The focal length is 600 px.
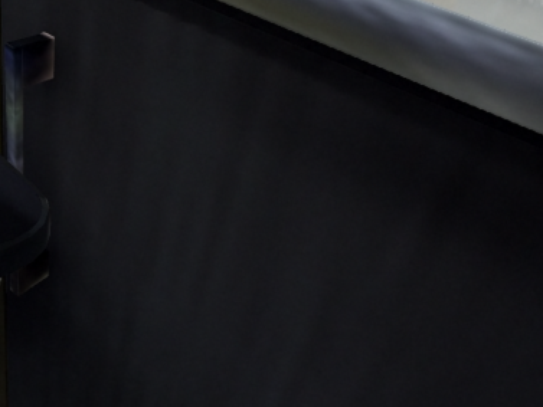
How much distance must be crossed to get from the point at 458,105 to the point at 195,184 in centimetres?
16.6

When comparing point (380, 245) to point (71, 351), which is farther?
point (71, 351)

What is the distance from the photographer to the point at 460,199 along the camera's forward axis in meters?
0.303

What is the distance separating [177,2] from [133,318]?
0.847 feet

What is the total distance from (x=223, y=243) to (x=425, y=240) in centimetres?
13.0

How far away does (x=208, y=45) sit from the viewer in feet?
1.087

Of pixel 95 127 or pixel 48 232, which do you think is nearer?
pixel 48 232

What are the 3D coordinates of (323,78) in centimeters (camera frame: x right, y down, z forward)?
(2.6, -6.3, 30.8)

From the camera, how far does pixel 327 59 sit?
303 mm

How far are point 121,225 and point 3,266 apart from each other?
0.708ft

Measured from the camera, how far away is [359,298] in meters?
0.358

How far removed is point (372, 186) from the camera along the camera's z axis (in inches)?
12.68

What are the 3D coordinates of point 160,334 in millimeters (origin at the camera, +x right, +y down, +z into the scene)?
(-87, 102, 467)

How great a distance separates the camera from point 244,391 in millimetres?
447

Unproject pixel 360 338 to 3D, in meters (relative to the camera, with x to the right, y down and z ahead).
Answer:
(0.053, 0.081, 0.371)

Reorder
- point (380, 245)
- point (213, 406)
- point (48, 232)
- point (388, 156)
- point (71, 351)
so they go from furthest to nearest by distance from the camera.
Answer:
1. point (71, 351)
2. point (213, 406)
3. point (380, 245)
4. point (388, 156)
5. point (48, 232)

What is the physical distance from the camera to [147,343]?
481 mm

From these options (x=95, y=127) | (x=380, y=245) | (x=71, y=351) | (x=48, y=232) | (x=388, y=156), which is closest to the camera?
(x=48, y=232)

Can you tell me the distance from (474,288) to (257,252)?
0.419ft

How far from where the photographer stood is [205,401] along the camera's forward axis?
18.76 inches

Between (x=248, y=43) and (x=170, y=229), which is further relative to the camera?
(x=170, y=229)

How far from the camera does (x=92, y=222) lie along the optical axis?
448mm

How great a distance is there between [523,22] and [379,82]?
65mm
